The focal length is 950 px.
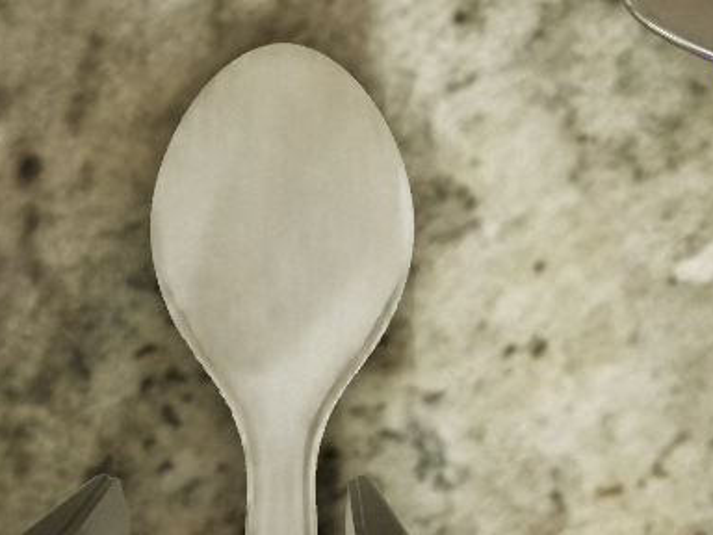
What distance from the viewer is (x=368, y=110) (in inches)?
5.32

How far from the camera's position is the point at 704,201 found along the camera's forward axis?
0.14 m

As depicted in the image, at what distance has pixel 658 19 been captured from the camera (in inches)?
5.43

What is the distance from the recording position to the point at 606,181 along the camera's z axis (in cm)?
14.2

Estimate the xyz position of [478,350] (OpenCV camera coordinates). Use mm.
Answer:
(18, 12, 142)

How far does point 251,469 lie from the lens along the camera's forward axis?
0.438 ft

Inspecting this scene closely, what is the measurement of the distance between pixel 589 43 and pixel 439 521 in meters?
0.07

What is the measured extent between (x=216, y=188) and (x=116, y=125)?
2.2 centimetres

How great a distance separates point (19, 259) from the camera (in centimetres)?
13.8

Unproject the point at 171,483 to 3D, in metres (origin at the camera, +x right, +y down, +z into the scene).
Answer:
(-0.027, 0.032, 0.141)

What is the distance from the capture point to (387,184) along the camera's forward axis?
0.434 feet

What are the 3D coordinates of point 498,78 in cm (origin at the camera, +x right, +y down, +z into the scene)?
(2.1, -2.8, 14.1)

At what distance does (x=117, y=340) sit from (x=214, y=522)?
0.03m

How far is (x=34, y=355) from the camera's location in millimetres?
139

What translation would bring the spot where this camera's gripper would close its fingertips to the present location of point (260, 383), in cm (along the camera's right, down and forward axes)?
(0.2, -1.3, 1.0)

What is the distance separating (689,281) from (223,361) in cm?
6.9

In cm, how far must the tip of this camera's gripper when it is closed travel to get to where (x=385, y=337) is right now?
3.4

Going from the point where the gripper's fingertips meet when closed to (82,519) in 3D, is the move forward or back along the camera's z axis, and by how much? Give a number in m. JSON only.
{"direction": "back", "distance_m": 0.021}

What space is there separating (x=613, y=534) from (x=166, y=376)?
0.07 m

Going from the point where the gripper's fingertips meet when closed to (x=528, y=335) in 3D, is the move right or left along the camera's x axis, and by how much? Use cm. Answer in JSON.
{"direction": "right", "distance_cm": 4.1}

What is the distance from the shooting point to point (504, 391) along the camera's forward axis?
0.14 metres

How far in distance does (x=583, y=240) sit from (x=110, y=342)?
7.2 cm
